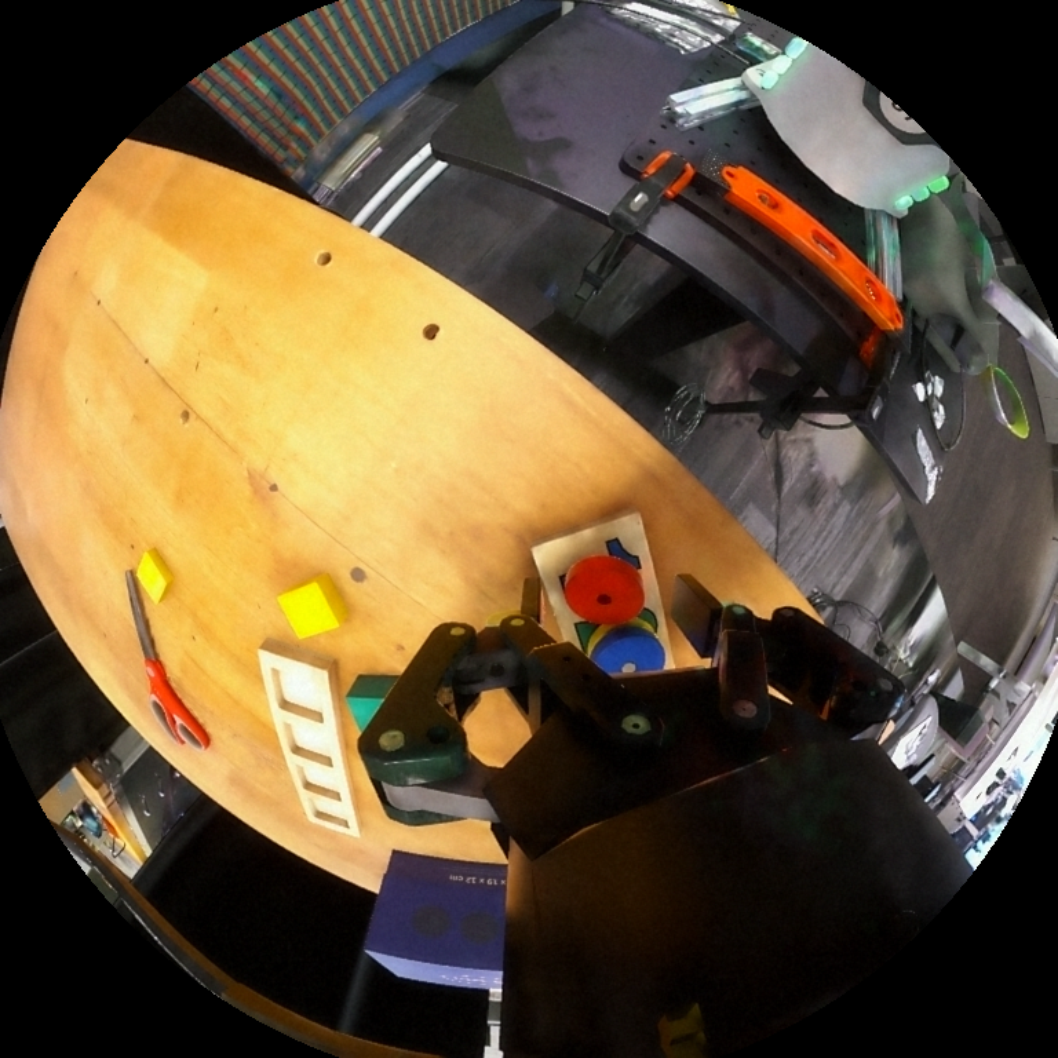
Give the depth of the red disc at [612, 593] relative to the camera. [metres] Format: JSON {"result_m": 0.16}
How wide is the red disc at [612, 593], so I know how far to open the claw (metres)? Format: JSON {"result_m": 0.03}
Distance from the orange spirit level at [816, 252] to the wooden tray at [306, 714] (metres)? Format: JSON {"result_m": 0.49}
